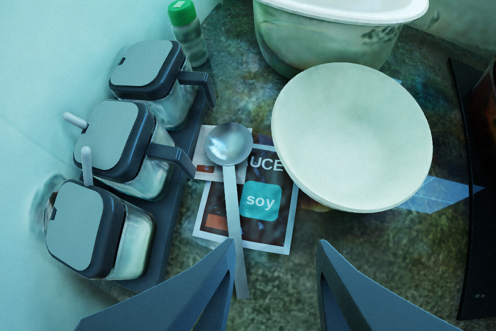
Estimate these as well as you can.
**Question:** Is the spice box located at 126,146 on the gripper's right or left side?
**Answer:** Left

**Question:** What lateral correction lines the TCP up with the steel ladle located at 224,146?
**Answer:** 0.063 metres left

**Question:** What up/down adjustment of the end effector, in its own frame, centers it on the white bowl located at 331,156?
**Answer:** 0.024 metres down

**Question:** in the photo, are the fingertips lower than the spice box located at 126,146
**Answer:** Yes

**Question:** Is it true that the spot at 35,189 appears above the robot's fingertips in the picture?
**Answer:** Yes

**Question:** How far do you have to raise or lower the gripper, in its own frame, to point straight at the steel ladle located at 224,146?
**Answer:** 0.014 metres down

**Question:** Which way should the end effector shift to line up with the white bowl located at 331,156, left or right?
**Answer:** Right

